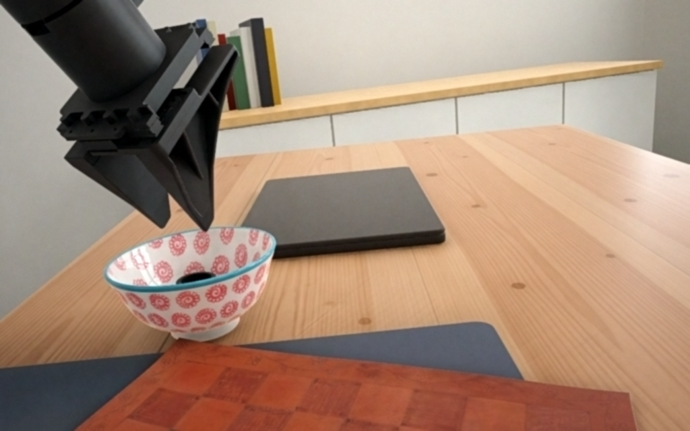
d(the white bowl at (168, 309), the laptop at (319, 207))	316 mm
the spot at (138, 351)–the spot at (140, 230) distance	323 mm
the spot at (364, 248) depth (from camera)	538 mm
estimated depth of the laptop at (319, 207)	653 mm
